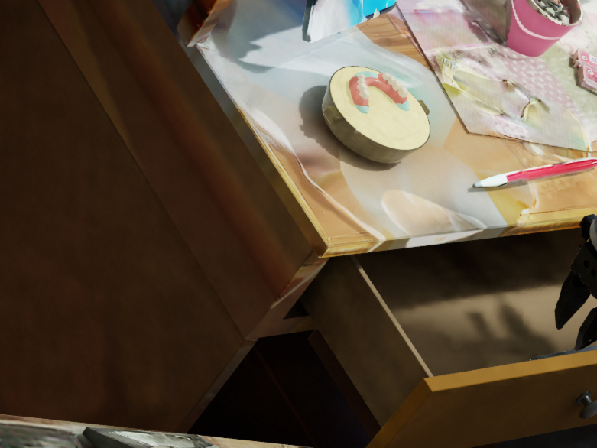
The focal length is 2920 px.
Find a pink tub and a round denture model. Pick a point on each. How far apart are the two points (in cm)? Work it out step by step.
Pink tub: pixel (520, 26), depth ≈ 247.5 cm
Round denture model: pixel (356, 105), depth ≈ 226.2 cm
Gap in the image plane ≈ 15.4 cm
Depth gap = 247.5 − 226.2 = 21.3 cm
Straight-line distance = √(gap in the image plane² + depth gap²) = √(15.4² + 21.3²) = 26.3 cm
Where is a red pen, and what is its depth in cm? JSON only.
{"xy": [563, 167], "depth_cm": 239.0}
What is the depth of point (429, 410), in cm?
216.5
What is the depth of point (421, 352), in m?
2.294
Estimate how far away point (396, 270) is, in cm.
235.1
